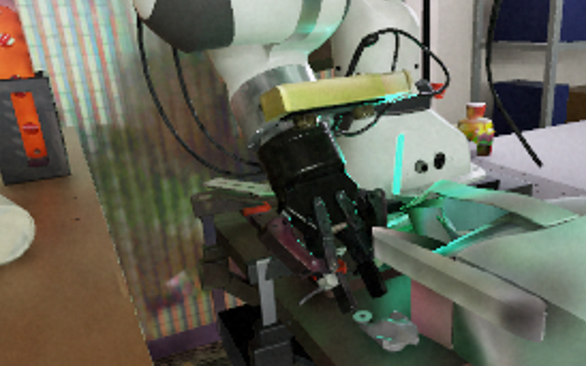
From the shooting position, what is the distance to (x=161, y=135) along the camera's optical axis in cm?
144.9

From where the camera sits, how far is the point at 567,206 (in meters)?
0.42

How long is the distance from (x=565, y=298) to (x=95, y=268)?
14.51 inches

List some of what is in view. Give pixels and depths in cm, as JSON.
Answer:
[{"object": "black box", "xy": [58, 165], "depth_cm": 73.8}, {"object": "small crumpled wrapper", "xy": [392, 328], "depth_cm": 42.0}, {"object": "long orange bar", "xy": [3, 58], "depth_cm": 68.8}, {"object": "small multicoloured container", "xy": [471, 125], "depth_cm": 95.6}]

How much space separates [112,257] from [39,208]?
0.20 m

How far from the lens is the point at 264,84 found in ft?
1.54

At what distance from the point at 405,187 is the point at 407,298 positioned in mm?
180

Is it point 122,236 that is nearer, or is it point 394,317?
point 394,317

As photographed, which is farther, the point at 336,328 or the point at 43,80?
the point at 43,80

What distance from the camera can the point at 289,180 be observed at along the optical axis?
0.46 meters

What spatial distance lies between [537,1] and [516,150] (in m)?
1.08

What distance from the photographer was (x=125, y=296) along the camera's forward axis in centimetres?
39.6

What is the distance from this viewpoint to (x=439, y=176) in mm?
654

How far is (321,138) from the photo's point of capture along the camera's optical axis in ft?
1.53

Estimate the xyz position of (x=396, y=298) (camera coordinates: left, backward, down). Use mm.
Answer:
(-105, -489, 116)

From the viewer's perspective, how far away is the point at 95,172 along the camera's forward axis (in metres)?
1.41

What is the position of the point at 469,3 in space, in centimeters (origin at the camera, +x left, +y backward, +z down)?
(-73.5, -203.3, -73.8)

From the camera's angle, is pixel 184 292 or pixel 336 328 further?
pixel 184 292
